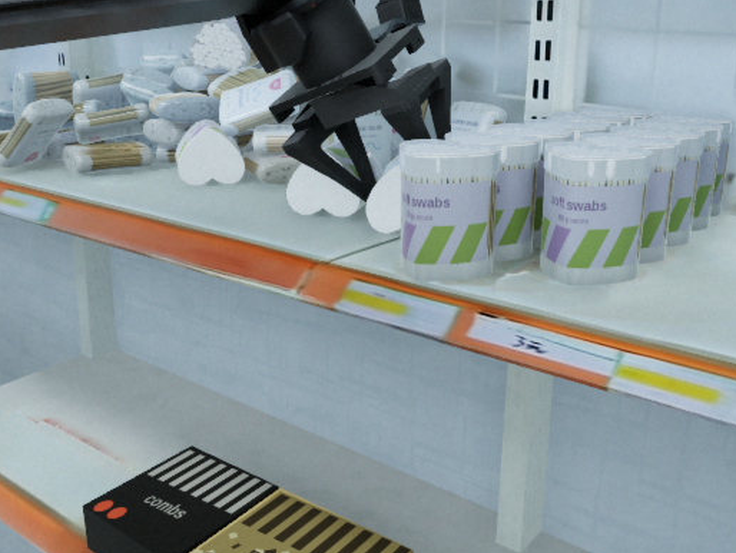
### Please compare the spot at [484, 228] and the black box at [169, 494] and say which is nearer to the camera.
The spot at [484, 228].

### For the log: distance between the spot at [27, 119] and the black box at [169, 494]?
Approximately 39.4 cm.

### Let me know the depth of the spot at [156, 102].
Approximately 79.0 cm.

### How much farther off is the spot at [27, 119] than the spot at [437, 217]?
Approximately 31.8 cm.

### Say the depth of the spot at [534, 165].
Approximately 49.4 cm.

